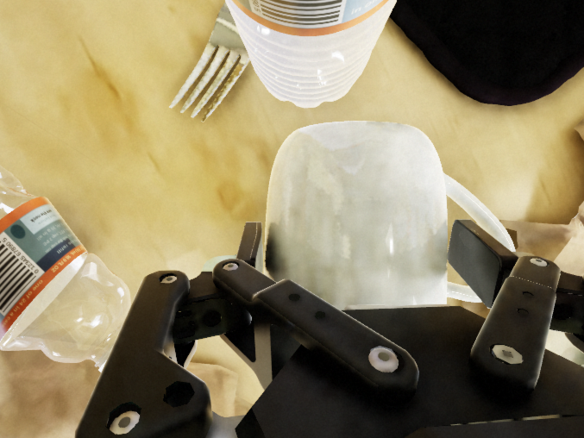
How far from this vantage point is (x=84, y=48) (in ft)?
0.66

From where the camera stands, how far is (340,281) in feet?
0.42

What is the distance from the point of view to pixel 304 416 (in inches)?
2.66

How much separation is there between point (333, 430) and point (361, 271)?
0.07 metres

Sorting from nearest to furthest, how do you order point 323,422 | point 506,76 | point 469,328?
point 323,422 → point 469,328 → point 506,76

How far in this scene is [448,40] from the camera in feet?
0.61

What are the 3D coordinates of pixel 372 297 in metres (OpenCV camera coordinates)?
(0.028, 0.028, 0.126)

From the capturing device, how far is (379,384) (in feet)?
0.22

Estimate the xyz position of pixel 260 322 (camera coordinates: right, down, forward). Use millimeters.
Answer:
(-8, 27, 94)

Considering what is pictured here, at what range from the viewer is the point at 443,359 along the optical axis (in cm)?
8.0

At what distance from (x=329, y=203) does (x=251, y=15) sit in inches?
2.55

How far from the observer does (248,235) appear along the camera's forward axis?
140mm

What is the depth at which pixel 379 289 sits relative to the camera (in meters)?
0.13

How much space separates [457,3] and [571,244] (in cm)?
13.7

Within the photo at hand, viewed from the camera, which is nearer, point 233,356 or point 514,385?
point 514,385

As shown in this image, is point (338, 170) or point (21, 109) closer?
point (338, 170)

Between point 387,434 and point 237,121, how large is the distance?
0.575 ft

